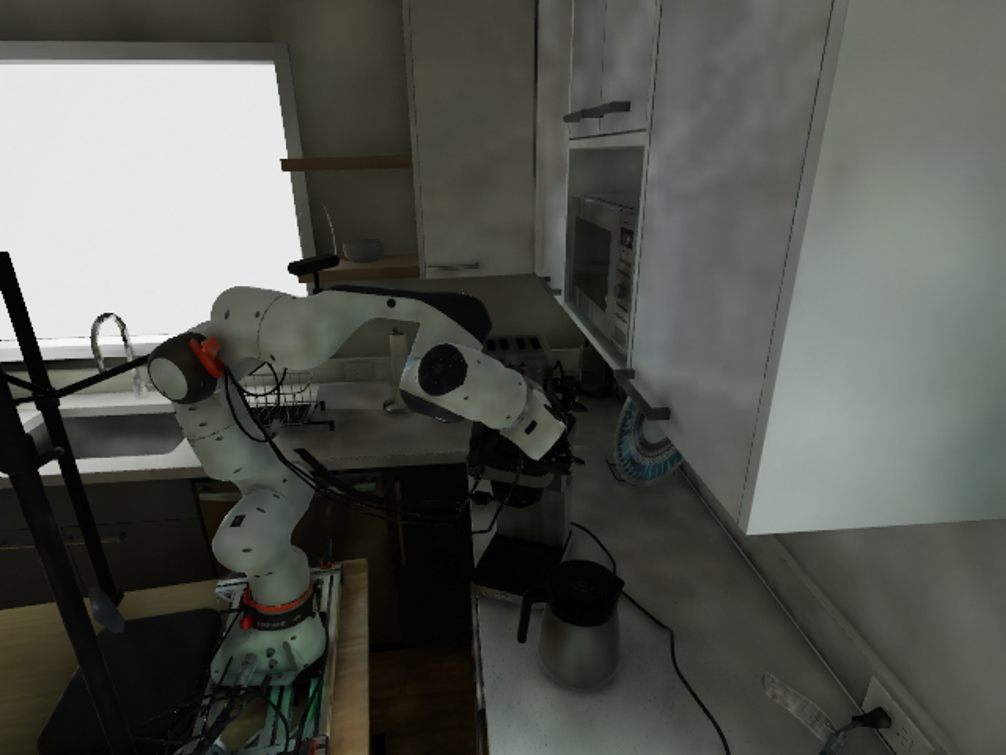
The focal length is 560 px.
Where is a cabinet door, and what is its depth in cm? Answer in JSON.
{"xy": [715, 238], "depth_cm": 64.5}
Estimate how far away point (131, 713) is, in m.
1.02
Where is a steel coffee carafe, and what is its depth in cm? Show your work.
Location: (583, 636)
Opposite edges: (518, 620), (619, 626)
Size in the image = √((619 - 518)² + (626 - 620)²) = 101 px
Actual size ≈ 17.8 cm
Distance = focal length × actual size / size in the image = 560 × 17.8 / 101 = 98.7 cm
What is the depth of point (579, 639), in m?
0.95
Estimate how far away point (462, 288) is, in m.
2.28
